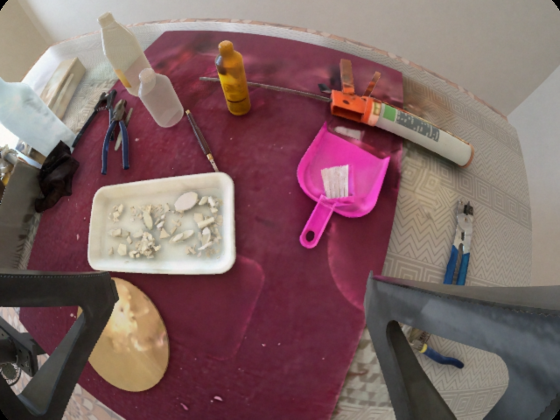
Looking through the camera, the white foam tray at pixel <99, 257> is about 32 centimeters away.
The 3D distance between the blue handled silver pliers at pixel <463, 227> and the spot at pixel <348, 192> comes to 24 centimeters.
In this photo, of the spot at pixel <86, 126> and the translucent bottle at pixel <126, 46>, the more distant one is the spot at pixel <86, 126>.
As the crow flies, the translucent bottle at pixel <126, 46> to the white foam tray at pixel <99, 257> is 39 centimeters.
The pink dustpan at pixel <364, 177> and the spot at pixel <266, 71> are 31 centimeters apart.
